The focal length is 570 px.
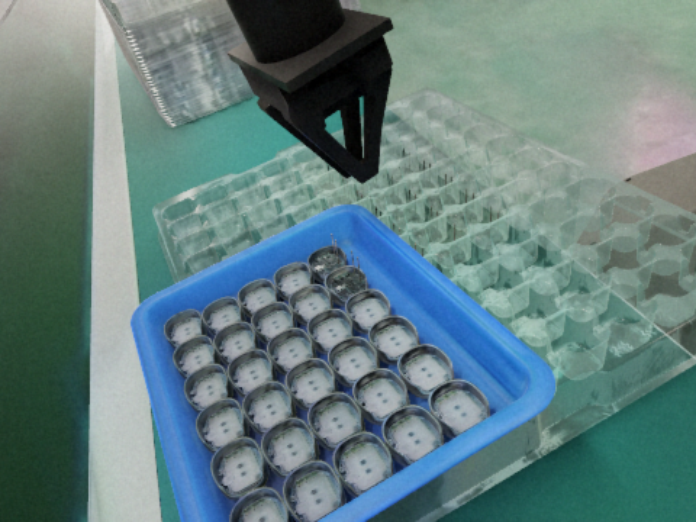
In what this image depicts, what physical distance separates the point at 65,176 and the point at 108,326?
14.57 inches

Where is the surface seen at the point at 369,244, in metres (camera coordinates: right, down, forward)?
(0.014, -0.011, 0.390)

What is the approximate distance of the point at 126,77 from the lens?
0.955 m

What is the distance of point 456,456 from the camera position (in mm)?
240

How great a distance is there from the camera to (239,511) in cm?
25.9

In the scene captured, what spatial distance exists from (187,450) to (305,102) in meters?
0.193

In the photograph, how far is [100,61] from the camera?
1.071 meters

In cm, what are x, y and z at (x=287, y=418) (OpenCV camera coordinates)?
(-3.0, 7.9, 28.8)

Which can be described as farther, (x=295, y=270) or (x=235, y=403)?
(x=295, y=270)

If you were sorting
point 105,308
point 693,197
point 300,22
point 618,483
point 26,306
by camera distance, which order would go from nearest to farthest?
point 618,483 < point 300,22 < point 105,308 < point 26,306 < point 693,197

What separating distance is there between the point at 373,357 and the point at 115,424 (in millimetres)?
180

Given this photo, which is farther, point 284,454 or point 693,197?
point 693,197

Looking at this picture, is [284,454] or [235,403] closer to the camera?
[284,454]

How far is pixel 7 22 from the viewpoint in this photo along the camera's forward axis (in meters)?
1.741

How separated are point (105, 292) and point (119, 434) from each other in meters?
0.162

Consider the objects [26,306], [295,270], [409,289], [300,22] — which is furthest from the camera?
[26,306]

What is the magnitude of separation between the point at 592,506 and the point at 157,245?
40.7 cm

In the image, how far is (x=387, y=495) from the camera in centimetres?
23.3

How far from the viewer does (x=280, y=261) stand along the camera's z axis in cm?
40.2

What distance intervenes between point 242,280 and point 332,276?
66 millimetres

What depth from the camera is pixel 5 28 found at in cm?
167.5

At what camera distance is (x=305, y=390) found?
1.010ft

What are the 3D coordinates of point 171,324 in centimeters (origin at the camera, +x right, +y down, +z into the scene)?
(-11.6, 4.2, 37.5)
